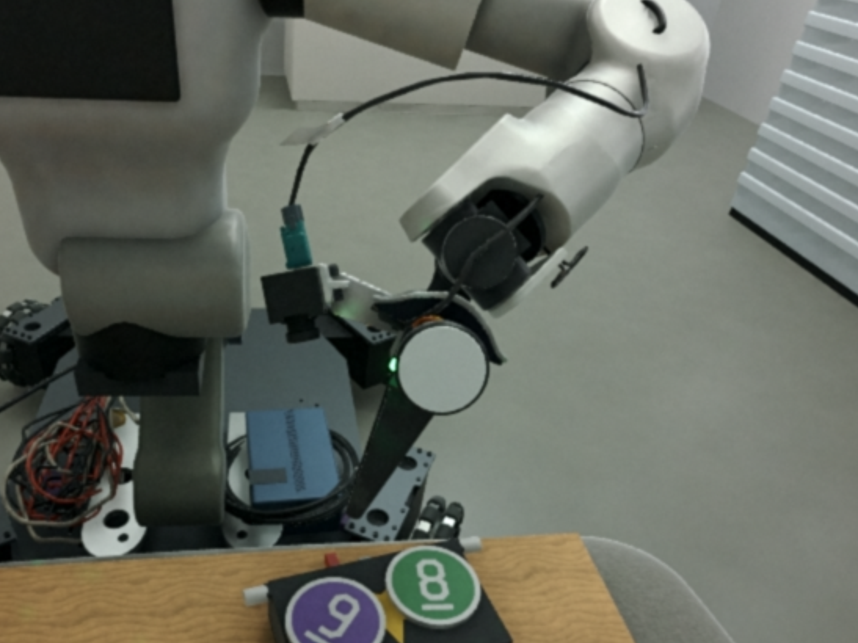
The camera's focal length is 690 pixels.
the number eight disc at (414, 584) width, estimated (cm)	6.2
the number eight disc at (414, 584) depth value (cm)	44.9
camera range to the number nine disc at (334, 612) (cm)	42.9
